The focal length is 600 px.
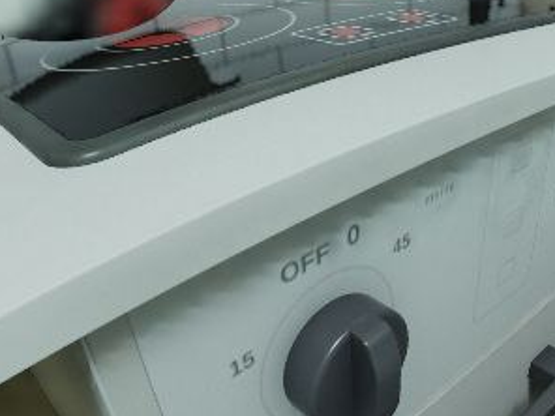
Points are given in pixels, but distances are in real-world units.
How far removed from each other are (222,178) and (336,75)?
68 millimetres

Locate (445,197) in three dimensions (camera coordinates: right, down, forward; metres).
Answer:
(0.051, -0.004, 0.181)

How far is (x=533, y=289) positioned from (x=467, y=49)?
12.1 cm

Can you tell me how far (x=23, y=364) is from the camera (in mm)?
96

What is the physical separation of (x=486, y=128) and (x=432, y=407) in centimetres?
12.3

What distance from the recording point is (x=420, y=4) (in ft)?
0.855

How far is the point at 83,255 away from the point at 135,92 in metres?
0.081

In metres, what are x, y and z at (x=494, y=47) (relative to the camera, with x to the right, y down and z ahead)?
(0.075, -0.060, 0.202)

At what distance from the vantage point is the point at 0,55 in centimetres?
26.0

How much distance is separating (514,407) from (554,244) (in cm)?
10.6

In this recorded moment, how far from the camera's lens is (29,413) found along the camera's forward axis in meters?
0.320

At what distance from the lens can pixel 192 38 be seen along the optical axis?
0.227 meters

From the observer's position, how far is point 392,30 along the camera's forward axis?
0.702ft

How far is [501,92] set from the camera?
16.0 centimetres

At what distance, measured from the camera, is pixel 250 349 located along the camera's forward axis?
5.83 inches

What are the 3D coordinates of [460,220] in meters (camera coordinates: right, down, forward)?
(0.060, 0.003, 0.191)

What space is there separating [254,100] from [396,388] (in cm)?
8.7

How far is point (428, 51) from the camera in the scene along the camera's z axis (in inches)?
7.76
